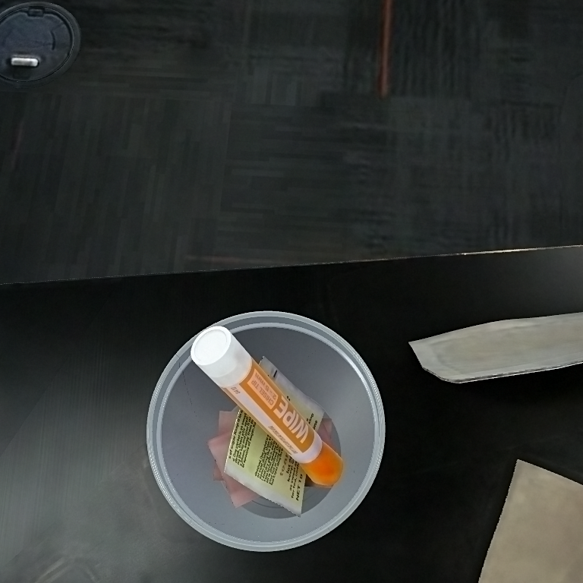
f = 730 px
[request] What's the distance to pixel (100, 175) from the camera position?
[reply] 1.56 meters
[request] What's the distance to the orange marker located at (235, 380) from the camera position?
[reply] 0.29 meters
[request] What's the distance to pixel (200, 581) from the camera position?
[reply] 0.37 meters
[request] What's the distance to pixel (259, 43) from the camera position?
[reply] 1.65 meters
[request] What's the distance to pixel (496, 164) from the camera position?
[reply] 1.54 meters
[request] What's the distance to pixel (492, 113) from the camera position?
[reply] 1.58 meters
